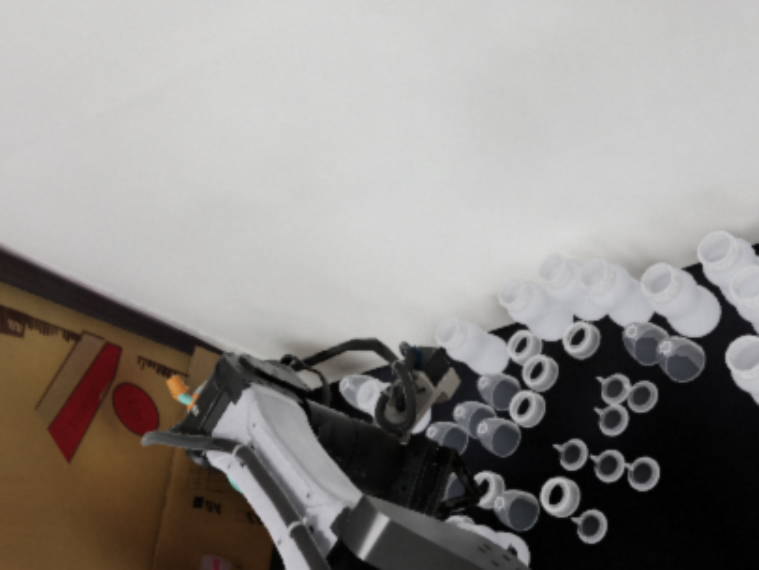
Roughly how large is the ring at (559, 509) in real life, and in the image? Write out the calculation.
True span ≈ 4.5 cm
Edge pixels: (541, 488), (577, 506)
Span in the image = sqrt((577 - 541)^2 + (506 - 488)^2) = 40 px
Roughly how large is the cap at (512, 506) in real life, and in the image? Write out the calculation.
True span ≈ 5.6 cm
Edge pixels: (494, 497), (537, 519)
Span in the image = sqrt((537 - 494)^2 + (519 - 497)^2) = 48 px
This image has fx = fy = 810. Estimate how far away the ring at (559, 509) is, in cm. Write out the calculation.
Depth = focal length * true span / span in the image = 810 * 4.5 / 40 = 91.1 cm
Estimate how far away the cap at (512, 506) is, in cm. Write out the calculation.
Depth = focal length * true span / span in the image = 810 * 5.6 / 48 = 94.5 cm
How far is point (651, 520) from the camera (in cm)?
83.0
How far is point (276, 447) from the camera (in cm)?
51.6
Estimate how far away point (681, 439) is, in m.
0.84
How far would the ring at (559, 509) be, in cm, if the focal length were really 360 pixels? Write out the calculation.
Depth = focal length * true span / span in the image = 360 * 4.5 / 40 = 40.5 cm
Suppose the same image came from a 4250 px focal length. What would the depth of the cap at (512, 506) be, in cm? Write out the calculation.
Depth = focal length * true span / span in the image = 4250 * 5.6 / 48 = 495.8 cm
